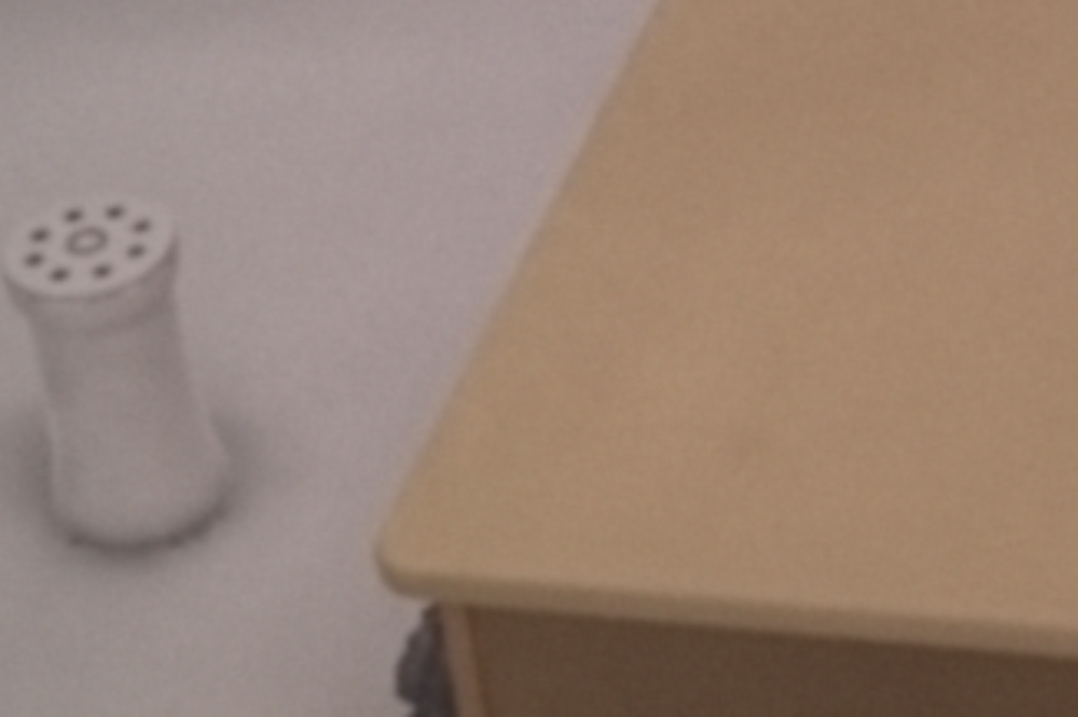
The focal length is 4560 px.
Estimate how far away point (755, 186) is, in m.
0.68
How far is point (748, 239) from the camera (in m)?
0.67
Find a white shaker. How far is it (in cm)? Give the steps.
Location: (87, 282)
Edge pixels: (76, 198), (155, 548)
Span in pixels = √((155 - 76)² + (548 - 198)²) = 359 px
True span ≈ 6.2 cm
Depth = focal length · true span / span in pixels = 4560 · 6.2 / 359 = 78.8 cm
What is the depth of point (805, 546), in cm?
60.8
